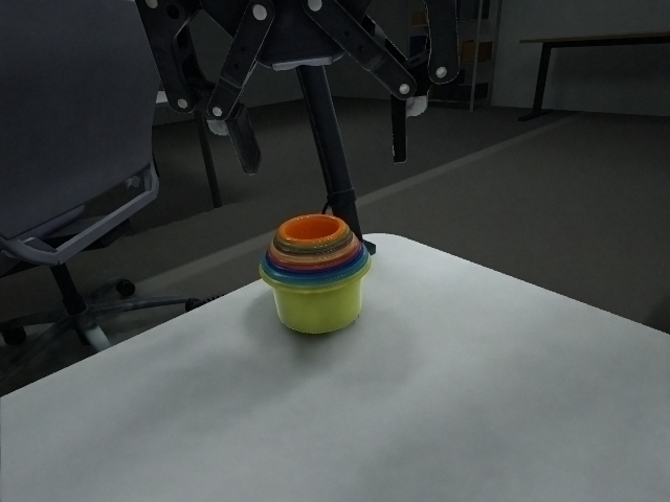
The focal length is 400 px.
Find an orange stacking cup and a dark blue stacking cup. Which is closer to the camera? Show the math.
Orange stacking cup: pixel (308, 227), depth ≈ 31.4 cm
Dark blue stacking cup: pixel (336, 268), depth ≈ 27.4 cm
Comparison: 27.4 < 31.4
Closer to the camera: dark blue stacking cup
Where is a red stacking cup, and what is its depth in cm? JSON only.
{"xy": [273, 258], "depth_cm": 28.4}
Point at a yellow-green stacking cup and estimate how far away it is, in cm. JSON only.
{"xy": [327, 300], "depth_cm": 28.3}
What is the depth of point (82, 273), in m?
1.712
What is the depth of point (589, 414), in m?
0.222
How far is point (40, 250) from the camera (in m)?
0.817
